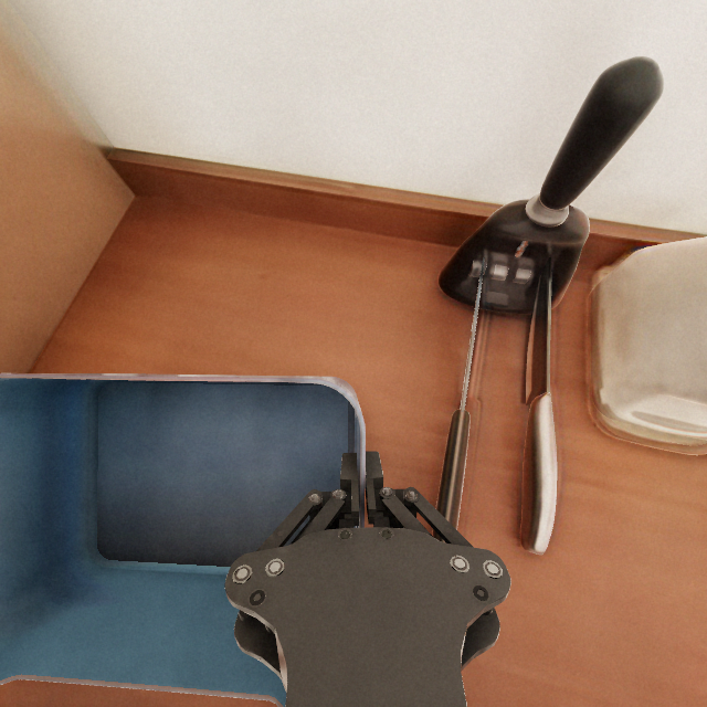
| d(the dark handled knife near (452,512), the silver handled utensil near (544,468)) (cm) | 7.7 |
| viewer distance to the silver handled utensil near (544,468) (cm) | 25.4 |
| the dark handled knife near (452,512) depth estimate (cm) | 24.7 |
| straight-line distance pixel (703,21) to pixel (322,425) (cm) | 34.1 |
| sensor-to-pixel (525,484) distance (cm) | 26.6 |
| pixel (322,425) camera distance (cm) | 26.0 |
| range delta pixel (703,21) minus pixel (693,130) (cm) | -4.9 |
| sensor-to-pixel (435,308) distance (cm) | 35.3 |
